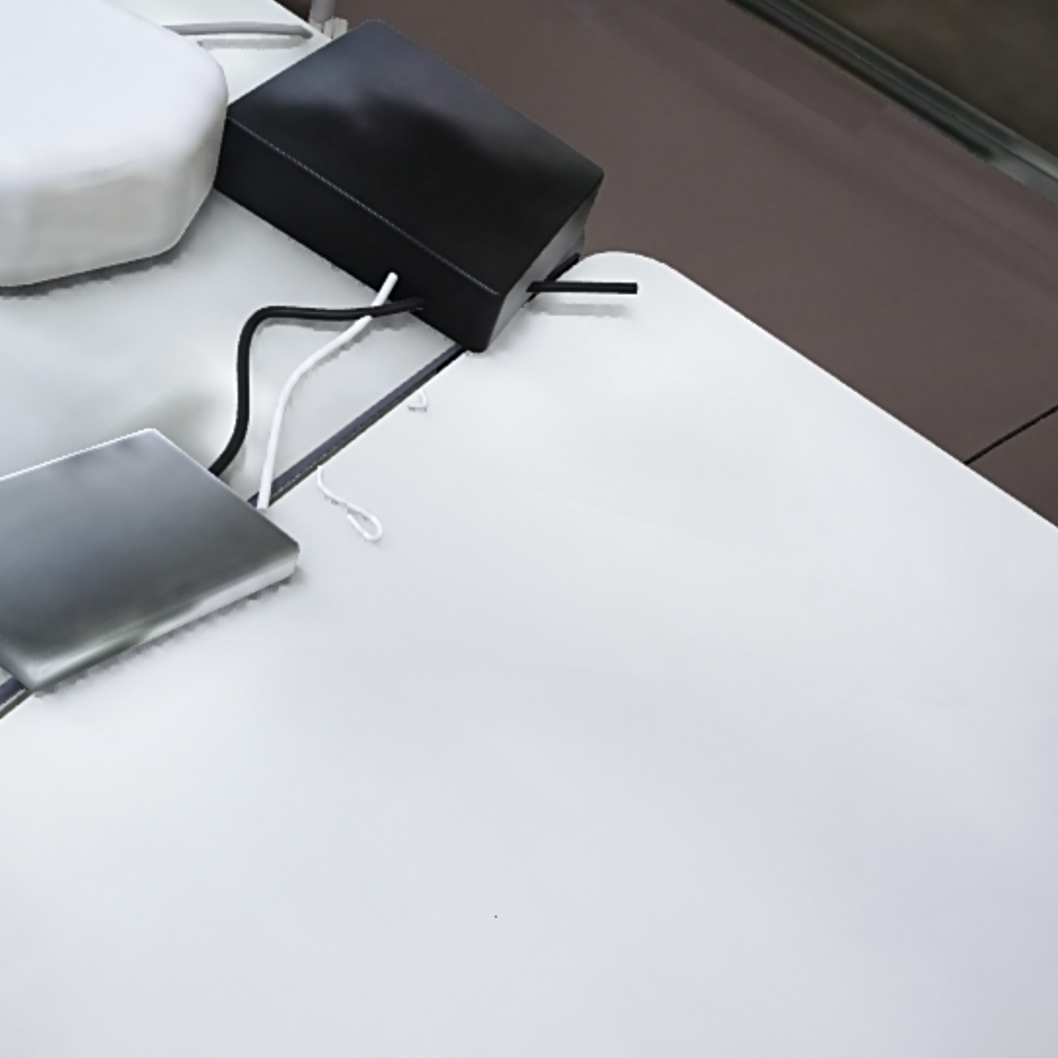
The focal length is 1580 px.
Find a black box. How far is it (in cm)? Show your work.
Pixel: (453, 195)
Opposite edges: (263, 83), (553, 267)
Apparent span = √((553 − 263)² + (267 − 83)²) = 343 px
Physical span ≈ 15.1 cm
Distance from the camera = focal length × physical span / apparent span = 1580 × 15.1 / 343 = 69.6 cm
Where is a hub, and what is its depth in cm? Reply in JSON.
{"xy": [57, 562], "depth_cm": 53.3}
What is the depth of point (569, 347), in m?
0.694
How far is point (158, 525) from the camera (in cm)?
55.4
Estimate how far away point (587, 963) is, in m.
0.510
